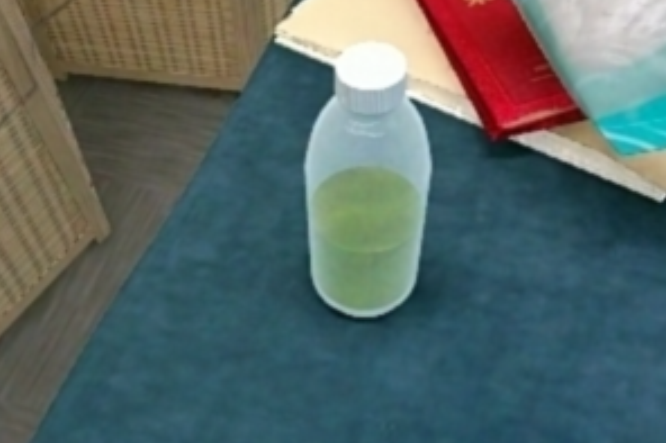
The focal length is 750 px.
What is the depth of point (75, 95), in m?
1.68
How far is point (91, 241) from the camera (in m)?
1.44
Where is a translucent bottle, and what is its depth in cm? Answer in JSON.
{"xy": [365, 183], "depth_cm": 33.7}
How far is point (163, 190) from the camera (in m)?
1.50
